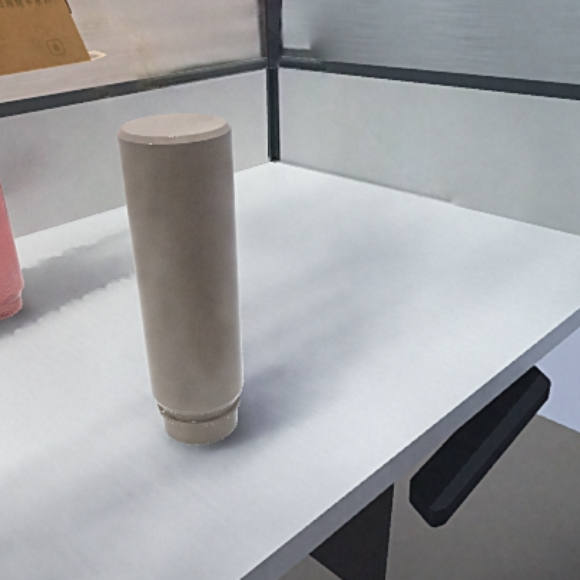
| real distance the spot at (188, 241) to the beige bottle at pixel (184, 284) (inches) | 0.9 |
| distance the spot at (209, 228) to the spot at (238, 324) (inches) | 2.6 |
| range the spot at (209, 171) to the spot at (181, 281) (inches) | 2.3 |
| camera depth of the beige bottle at pixel (184, 284) (inches) | 13.1 |
| lens-to-spot at (209, 171) distance (inches) | 12.4 |
| range to the spot at (209, 228) (inches) | 12.8 |
